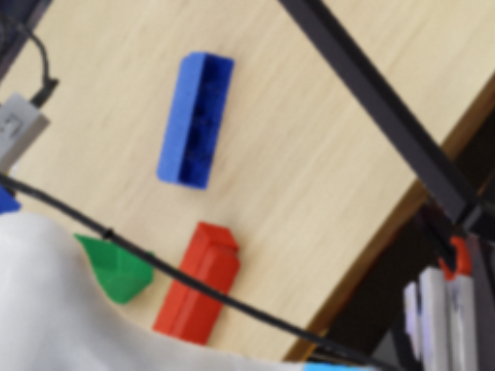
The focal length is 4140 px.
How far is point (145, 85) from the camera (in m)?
4.101
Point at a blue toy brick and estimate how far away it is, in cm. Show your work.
Location: (196, 128)
Endpoints: (187, 187), (216, 55)
Size in pixels = √((216 − 187)² + (187 − 55)²) = 135 px
Actual size ≈ 12.8 cm
Depth = focal length × actual size / size in pixels = 4140 × 12.8 / 135 = 392.5 cm
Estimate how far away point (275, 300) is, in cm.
370.1
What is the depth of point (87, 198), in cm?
416.9
